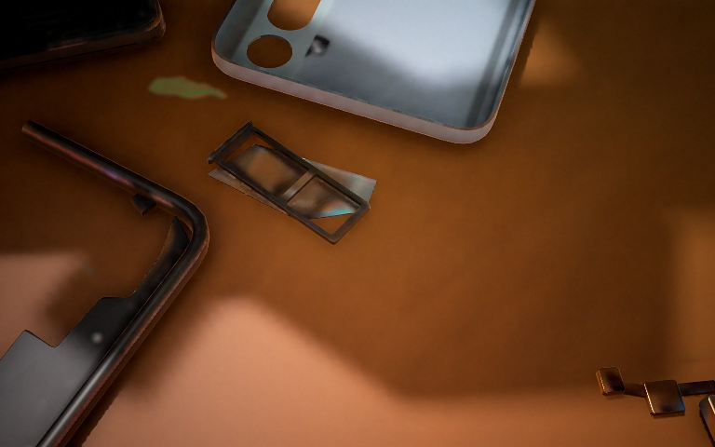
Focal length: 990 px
Guess how far the small flex cable at 667,395 is from the lens. Report lengths in centimeters. 22.2 cm.
What's the range from the camera to the sim tray at 276,178? Report lengths in centimeters. 25.2 cm.
Looking at this photo, is point 172,235 or point 520,81 farther from where the picture was taken? Point 520,81.
point 320,48 further than 13 cm from cam Yep.
Compute the depth of point 681,57 in camera coordinates. Report lengths in centimeters. 28.5 cm.
What's the distance between the sim tray at 276,178 and the small flex cable at 667,395? Report lengths in centimeters. 10.7 cm.
